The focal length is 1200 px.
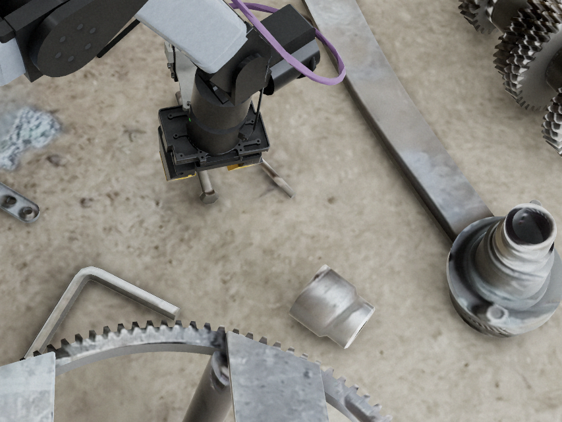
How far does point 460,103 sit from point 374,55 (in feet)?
0.39

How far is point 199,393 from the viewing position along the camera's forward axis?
3.337 feet

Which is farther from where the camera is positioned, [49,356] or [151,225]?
[151,225]

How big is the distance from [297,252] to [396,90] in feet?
0.81

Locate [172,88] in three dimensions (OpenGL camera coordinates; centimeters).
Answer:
(-12.6, 14.3, -139.9)

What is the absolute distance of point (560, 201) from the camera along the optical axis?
1.37m

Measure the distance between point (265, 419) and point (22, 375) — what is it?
7.31 inches

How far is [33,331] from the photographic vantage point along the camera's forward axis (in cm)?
122.2

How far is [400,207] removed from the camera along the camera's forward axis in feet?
4.41

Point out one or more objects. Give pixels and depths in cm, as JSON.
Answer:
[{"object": "silver large socket", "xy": [323, 310], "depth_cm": 120.7}, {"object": "steel bearing hub", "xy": [507, 272], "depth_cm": 120.5}, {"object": "steel ring gear stand", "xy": [238, 367], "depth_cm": 92.4}, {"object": "long metal rod", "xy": [209, 192], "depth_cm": 130.4}]

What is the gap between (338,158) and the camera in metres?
1.37

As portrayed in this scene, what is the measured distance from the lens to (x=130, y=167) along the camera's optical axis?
1.34 m

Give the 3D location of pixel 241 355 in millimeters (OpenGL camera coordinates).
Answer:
(-31, -112, -929)

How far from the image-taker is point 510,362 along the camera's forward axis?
1.26 m

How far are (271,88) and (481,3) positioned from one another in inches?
15.17

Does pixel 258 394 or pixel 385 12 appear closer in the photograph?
pixel 258 394

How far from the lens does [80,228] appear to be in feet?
4.23

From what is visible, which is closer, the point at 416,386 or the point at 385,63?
the point at 416,386
